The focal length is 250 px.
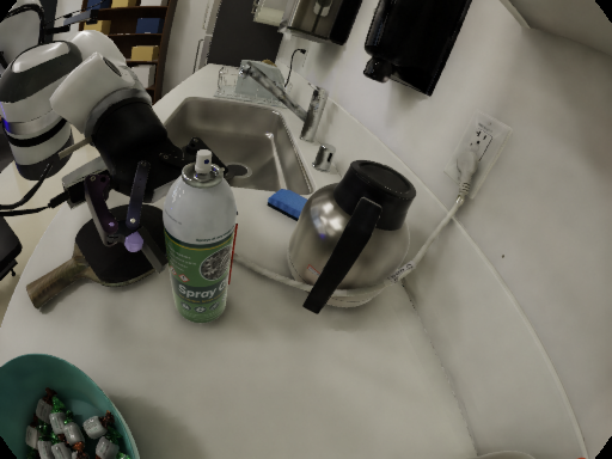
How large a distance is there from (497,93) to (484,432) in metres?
0.47

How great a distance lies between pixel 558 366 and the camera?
15.2 centimetres

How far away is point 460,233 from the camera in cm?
31.5

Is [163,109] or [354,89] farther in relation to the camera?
[163,109]

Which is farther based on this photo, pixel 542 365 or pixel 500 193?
pixel 500 193

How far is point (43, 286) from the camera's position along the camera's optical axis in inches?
7.23

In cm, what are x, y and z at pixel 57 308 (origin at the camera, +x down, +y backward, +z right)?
(9.7, -19.4, -30.4)

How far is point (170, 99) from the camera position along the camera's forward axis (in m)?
0.82

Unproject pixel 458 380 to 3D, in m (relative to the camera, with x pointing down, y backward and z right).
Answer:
(0.216, -0.272, 0.217)

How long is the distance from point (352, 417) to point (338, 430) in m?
0.02

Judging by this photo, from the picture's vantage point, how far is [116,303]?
24.0 centimetres

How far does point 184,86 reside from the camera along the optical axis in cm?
102.9

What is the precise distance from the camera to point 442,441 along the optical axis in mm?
212

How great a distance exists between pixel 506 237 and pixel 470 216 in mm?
68

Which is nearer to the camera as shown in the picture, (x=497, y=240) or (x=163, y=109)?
(x=497, y=240)

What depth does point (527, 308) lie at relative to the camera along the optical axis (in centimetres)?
21.2

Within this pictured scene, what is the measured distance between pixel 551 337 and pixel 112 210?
2.058 ft
